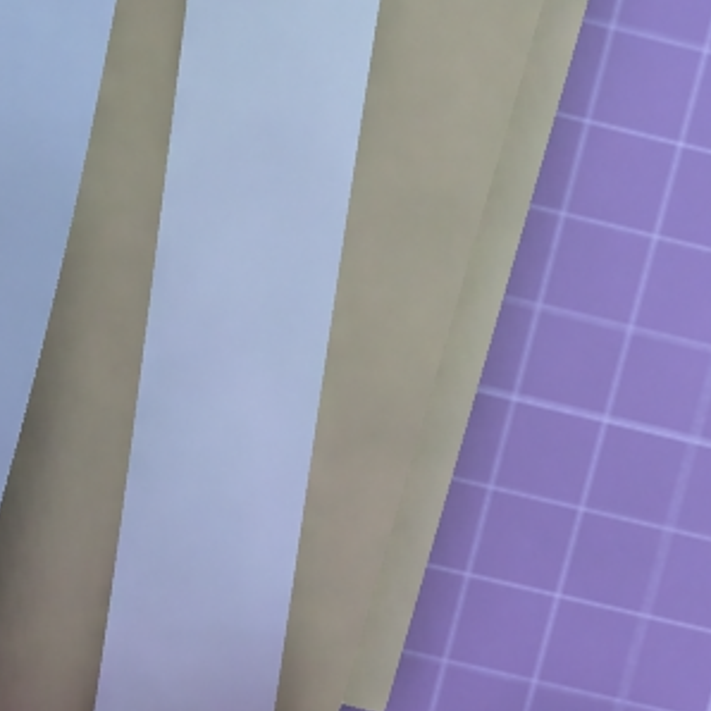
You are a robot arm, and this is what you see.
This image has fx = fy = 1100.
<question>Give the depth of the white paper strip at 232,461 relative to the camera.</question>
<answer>4.4in.</answer>
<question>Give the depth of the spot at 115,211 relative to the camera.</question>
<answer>4.4in.</answer>
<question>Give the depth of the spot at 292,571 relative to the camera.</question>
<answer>4.4in.</answer>
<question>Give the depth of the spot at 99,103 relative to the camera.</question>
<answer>4.3in.</answer>
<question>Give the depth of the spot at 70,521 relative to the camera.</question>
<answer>4.4in.</answer>
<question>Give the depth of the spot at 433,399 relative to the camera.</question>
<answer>4.6in.</answer>
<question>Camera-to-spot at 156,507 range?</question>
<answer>4.4in.</answer>
